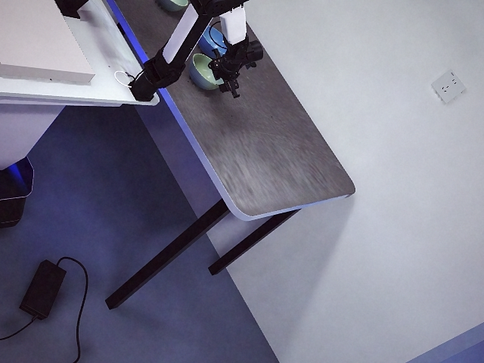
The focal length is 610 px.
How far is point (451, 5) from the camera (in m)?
2.084
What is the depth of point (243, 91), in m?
2.176
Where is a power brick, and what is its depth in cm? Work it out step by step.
Position in the image: (47, 277)
Opposite edges: (29, 285), (55, 297)
Apparent span = sqrt((55 - 29)**2 + (297 - 285)**2) = 29 px
Actual span ~ 9.4 cm
Depth = focal length * actual span / apparent span = 610 * 9.4 / 29 = 197.7 cm
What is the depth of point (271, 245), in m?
2.598
